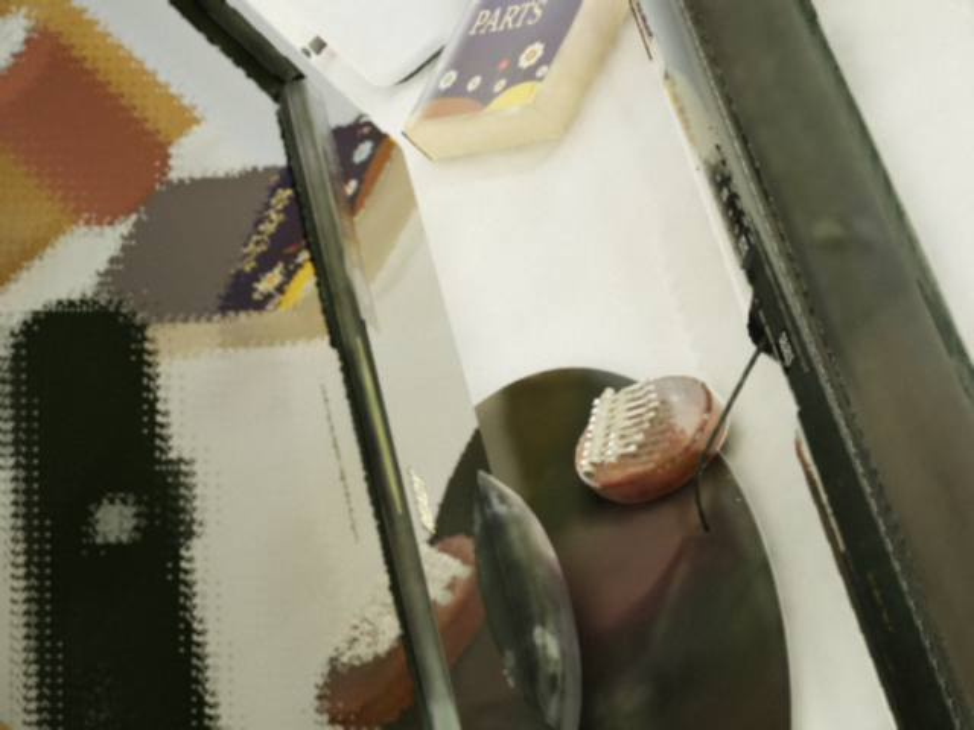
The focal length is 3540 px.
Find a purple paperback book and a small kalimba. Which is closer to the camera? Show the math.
Purple paperback book: at (536, 44), depth ≈ 175.4 cm
Small kalimba: at (612, 457), depth ≈ 149.1 cm
Comparison: 149.1 < 175.4
Closer: small kalimba
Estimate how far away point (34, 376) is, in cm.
118.8
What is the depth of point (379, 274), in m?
1.574
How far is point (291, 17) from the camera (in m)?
2.171
